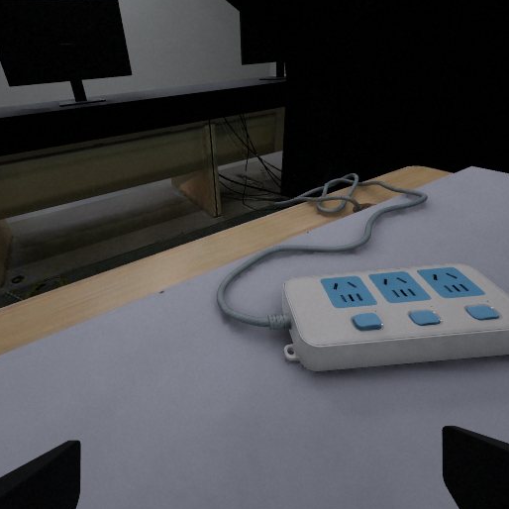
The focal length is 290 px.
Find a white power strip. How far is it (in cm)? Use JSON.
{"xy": [443, 297], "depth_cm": 22.6}
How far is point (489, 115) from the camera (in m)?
1.080
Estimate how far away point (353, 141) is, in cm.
138.1
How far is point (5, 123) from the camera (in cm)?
112.1
